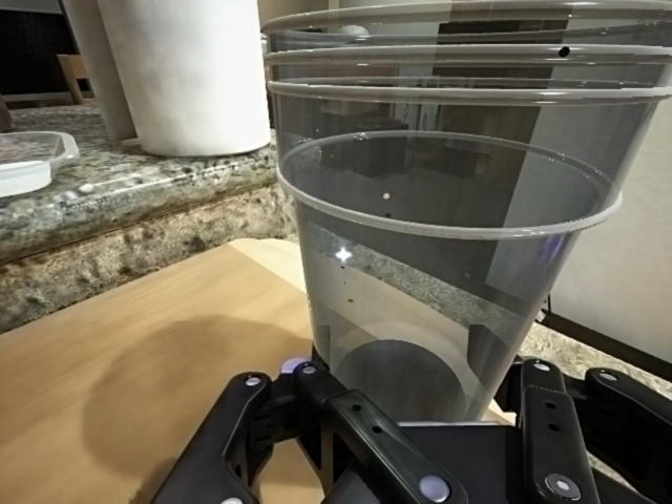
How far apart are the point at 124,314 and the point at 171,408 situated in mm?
101

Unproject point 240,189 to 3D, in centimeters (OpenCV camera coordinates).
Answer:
(-9.8, -6.4, 33.3)

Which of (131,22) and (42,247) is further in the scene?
(131,22)

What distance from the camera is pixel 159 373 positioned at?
19.9 cm

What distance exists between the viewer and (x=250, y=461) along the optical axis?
4.04 inches

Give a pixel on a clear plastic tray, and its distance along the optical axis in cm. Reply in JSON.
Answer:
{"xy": [28, 163], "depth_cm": 28.7}

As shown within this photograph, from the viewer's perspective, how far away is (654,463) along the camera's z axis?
0.294 feet

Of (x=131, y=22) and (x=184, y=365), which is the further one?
(x=131, y=22)

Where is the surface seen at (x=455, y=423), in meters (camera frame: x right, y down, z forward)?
(0.033, 0.048, 0.091)

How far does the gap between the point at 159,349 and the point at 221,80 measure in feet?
0.736

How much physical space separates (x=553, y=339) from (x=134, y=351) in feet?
1.055

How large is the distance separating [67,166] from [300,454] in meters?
0.304

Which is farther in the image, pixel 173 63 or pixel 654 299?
pixel 654 299

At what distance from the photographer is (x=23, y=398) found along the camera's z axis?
18.3cm

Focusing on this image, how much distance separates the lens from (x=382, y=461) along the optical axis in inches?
2.74

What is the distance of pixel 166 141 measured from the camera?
29.6 cm

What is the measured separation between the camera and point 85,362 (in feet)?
0.671

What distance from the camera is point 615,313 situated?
4.096 feet
